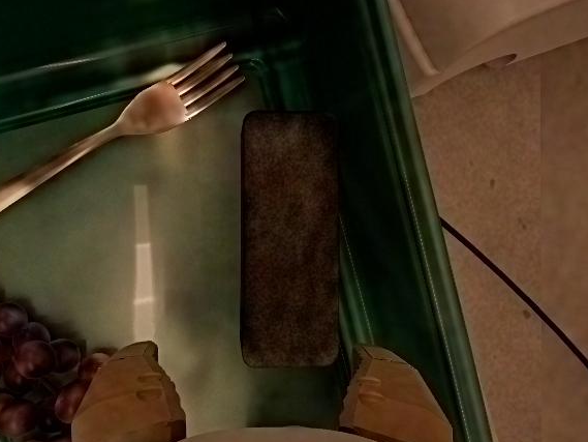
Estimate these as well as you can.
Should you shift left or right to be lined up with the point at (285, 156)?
right
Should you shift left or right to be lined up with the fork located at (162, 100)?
left
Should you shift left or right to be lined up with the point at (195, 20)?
left
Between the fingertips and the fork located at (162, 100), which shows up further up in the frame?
the fork located at (162, 100)
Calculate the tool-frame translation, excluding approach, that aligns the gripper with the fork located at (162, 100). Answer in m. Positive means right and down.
-0.049, -0.121
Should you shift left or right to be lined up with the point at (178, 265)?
left
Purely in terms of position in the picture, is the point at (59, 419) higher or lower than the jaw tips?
lower
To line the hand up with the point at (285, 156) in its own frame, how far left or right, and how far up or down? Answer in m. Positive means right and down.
0.015, -0.090
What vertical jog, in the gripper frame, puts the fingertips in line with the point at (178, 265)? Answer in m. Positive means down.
-0.031
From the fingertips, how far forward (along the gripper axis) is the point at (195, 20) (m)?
0.057
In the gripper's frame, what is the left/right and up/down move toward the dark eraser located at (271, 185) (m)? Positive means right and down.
0.008, -0.076
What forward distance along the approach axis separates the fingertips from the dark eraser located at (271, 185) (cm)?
2.2
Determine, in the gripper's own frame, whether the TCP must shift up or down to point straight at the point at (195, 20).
up
